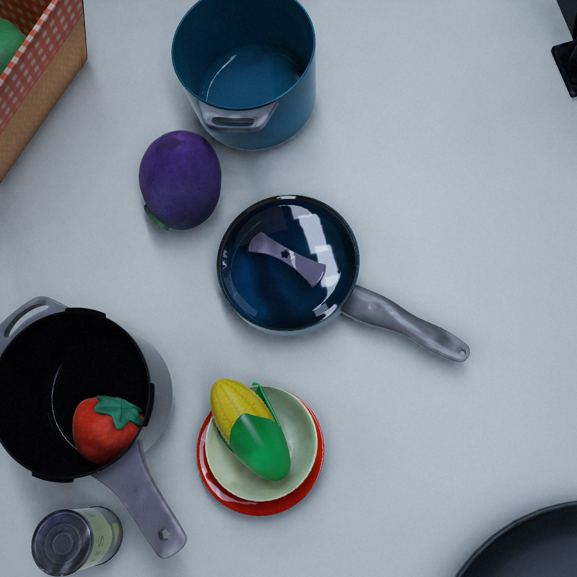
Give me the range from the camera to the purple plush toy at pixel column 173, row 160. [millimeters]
Its depth is about 533 mm.

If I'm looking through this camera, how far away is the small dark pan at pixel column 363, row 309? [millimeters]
About 529 mm from the camera.

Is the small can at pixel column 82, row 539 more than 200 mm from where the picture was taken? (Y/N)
Y

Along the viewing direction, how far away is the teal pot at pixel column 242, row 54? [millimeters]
Maybe 626 mm.

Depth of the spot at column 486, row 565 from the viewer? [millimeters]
487 mm, roughly.

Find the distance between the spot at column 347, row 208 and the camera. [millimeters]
It's 579 mm away.

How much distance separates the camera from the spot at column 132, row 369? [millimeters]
Maybe 548 mm.

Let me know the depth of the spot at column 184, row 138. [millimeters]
I'd estimate 542 mm.

